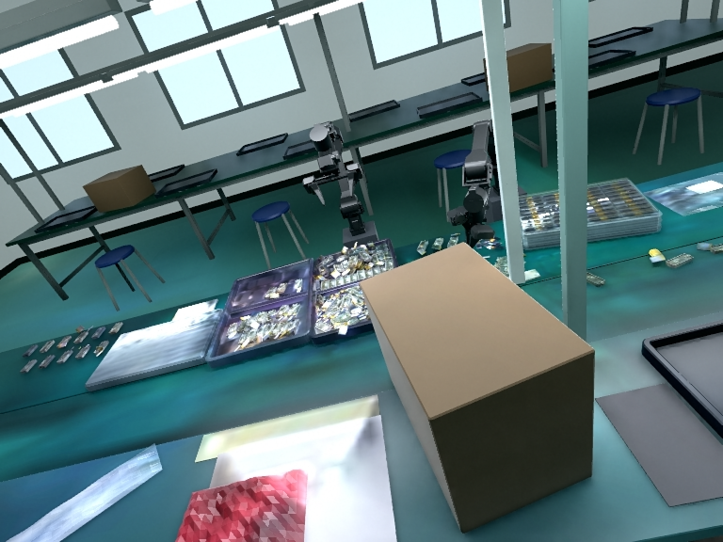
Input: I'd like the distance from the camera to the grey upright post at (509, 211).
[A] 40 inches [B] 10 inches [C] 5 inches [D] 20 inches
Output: [A]
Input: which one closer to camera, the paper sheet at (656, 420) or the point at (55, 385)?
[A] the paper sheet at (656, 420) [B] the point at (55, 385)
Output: [A]
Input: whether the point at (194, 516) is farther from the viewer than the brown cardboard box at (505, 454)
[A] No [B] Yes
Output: [B]
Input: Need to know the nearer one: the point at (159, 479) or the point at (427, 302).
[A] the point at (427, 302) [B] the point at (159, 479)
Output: [A]
